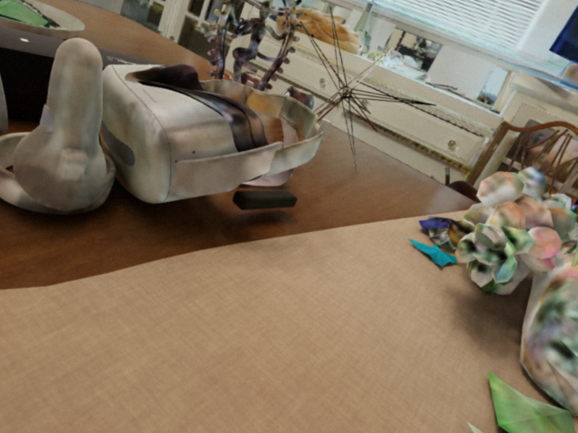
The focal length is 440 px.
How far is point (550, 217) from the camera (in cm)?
39.9
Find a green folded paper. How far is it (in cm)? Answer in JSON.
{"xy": [555, 432], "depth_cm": 28.5}
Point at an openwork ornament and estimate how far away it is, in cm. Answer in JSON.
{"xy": [239, 57], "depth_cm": 61.6}
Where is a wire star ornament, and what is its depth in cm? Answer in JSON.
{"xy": [338, 102], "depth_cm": 68.1}
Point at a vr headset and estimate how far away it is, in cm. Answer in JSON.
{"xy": [217, 130], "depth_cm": 34.8}
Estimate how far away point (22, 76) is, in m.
0.42
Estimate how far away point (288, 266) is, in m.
0.37
